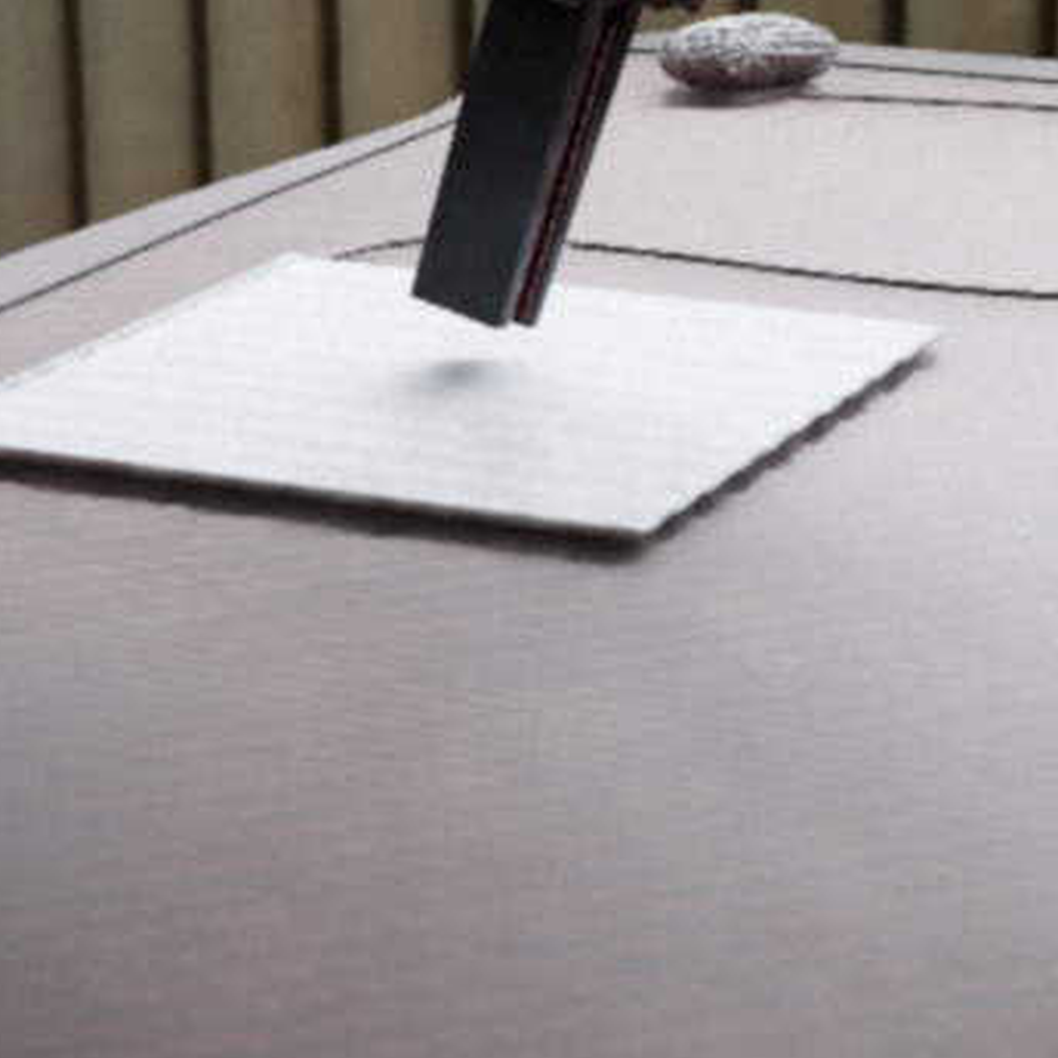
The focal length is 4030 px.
how far the small white yarn ball at (x=741, y=66) from the white knitted fabric at (x=522, y=424)
[A] 648 mm
[B] 357 mm
[B]
Judging by the image, how wide do you think the small white yarn ball is?
23 mm
Longest side of the small white yarn ball — how long?
[A] 31 mm
[B] 54 mm
[B]
Of the white knitted fabric and the small white yarn ball, which is a longer way from the camera?
[A] the white knitted fabric
[B] the small white yarn ball
[B]
